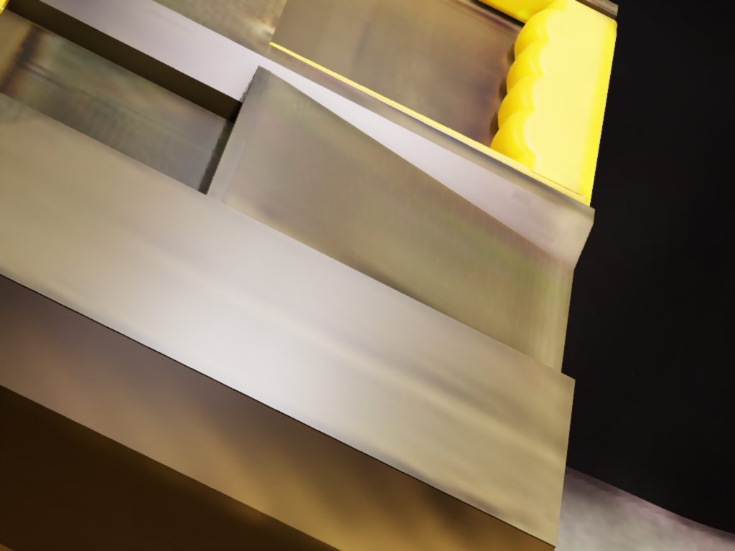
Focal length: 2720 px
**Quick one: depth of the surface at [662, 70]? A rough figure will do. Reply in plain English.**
The depth is 7ft.

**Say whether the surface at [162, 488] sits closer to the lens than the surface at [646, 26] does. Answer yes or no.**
yes

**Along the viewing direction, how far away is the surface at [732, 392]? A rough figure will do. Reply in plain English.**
Estimated at 8ft.

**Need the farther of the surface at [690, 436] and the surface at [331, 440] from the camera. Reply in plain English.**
Looks like the surface at [690, 436].

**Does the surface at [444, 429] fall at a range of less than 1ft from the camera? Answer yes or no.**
no

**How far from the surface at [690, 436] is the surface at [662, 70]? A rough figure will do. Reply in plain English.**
About 1ft.

